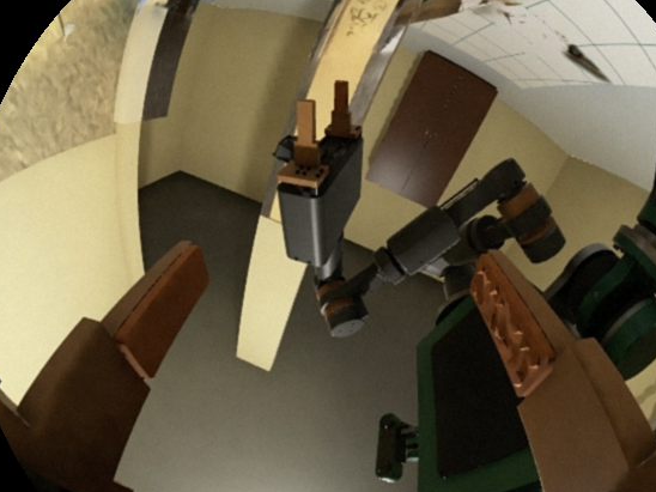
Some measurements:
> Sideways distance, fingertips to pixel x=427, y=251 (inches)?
From here, 3.9 in right.
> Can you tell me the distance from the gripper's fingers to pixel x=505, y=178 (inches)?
approx 12.8 in
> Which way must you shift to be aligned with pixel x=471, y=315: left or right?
Pixel x=471, y=315? right.
